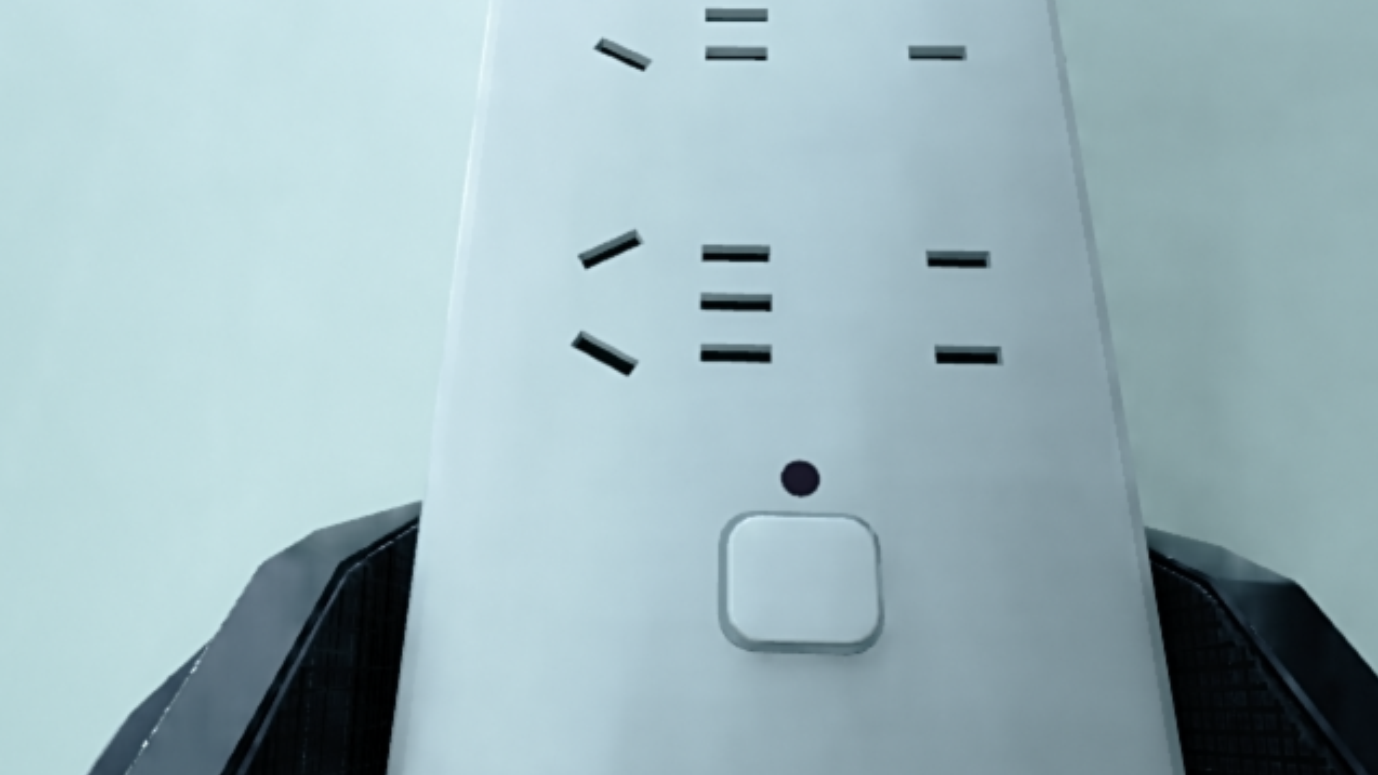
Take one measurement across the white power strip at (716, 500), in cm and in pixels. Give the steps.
Physical size ≈ 6.7 cm
Endpoints: (422, 500), (1140, 500)
Size in the image = 1140 - 422 = 718 px
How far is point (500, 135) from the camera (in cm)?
10.4
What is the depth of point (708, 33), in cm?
10.8
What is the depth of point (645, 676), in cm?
8.1
